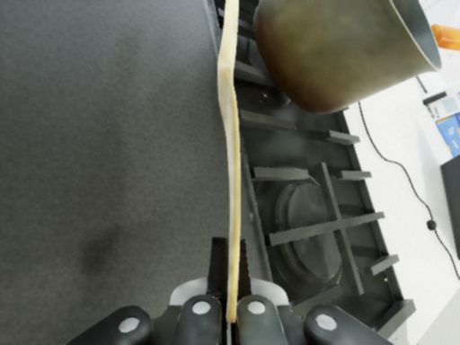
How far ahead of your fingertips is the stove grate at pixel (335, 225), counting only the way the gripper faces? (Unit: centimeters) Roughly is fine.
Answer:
Approximately 16 cm
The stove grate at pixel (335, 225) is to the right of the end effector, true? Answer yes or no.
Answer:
Yes
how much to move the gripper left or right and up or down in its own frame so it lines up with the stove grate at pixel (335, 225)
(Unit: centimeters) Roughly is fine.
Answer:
Right by 12 cm / down by 7 cm
